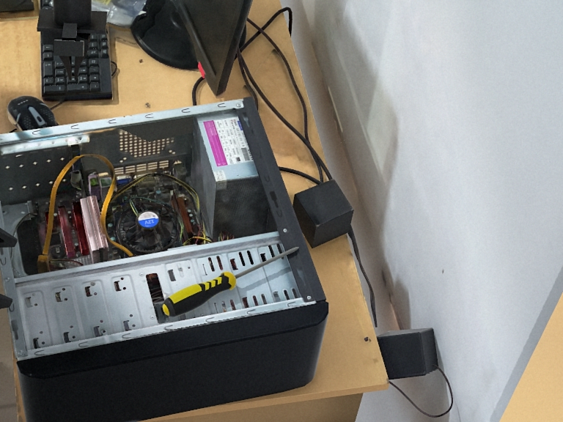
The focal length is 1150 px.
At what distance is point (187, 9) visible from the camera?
1972 mm

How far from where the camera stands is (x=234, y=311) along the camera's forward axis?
1.510 m

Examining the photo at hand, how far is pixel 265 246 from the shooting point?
5.232 feet

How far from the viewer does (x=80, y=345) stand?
145.7 cm

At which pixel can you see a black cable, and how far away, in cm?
(295, 131), 193.5 cm

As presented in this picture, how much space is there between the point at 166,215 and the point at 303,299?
31.4 centimetres

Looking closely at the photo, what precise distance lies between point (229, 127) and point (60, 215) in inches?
11.53

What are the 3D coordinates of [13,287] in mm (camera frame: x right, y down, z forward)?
(-349, 100, 1501)

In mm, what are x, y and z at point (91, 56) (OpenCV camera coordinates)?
(-328, -267, 1985)

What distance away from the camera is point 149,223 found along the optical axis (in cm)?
171.5

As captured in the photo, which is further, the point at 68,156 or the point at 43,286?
the point at 68,156

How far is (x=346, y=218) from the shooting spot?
5.854 feet

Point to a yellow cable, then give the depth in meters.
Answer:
(113,243), 1.676 meters

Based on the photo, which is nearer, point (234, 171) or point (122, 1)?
point (234, 171)

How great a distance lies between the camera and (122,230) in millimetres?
1733

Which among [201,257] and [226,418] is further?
[226,418]

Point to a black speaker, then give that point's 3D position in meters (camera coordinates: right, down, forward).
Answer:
(322, 205), at (0.063, -0.008, 1.779)

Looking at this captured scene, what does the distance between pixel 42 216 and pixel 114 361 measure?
15.66 inches

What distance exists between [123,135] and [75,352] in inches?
16.19

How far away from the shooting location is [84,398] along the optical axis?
4.891 ft
